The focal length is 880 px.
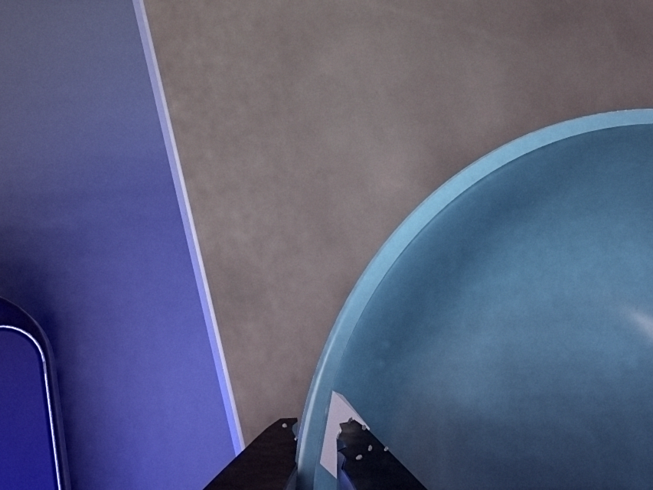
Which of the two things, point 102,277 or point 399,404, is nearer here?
point 399,404

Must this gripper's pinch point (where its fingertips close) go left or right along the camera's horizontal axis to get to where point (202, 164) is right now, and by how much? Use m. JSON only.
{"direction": "left", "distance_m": 0.024}

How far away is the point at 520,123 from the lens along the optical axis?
195 mm

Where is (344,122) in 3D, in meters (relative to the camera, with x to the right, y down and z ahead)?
(0.004, -0.026, 0.188)

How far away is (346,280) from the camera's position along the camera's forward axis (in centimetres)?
18.2

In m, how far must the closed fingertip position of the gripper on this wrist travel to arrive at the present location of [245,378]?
0.039

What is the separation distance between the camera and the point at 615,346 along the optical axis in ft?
0.595

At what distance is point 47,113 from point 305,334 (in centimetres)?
82.9

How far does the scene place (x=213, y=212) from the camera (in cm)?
18.0

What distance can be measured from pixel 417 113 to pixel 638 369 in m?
0.071

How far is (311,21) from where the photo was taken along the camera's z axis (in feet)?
0.626

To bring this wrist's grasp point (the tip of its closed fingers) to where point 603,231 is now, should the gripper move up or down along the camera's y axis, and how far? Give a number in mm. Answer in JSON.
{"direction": "up", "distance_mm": 35}

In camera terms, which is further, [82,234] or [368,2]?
[82,234]

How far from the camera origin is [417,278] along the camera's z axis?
0.158m

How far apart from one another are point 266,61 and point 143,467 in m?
0.773

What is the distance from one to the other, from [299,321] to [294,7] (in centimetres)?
6.8

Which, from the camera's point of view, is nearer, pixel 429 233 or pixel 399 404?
pixel 429 233

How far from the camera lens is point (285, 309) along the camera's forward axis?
0.586 ft

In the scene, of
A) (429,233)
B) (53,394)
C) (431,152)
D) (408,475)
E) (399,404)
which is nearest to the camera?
(408,475)

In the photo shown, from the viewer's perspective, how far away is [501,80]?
7.72 inches

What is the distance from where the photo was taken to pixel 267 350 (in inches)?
6.96

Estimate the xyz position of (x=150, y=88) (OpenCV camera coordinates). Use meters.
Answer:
(-0.192, -0.171, 0.963)

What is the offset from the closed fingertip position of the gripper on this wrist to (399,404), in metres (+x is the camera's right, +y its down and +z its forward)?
(0.016, -0.002, 0.030)

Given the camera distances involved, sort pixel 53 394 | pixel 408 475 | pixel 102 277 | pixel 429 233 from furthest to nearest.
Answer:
pixel 102 277 → pixel 53 394 → pixel 429 233 → pixel 408 475

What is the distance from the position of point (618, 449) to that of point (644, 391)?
0.013m

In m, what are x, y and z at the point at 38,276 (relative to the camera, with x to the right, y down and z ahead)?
(-0.296, 0.033, 0.908)

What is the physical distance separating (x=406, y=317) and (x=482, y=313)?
0.020 metres
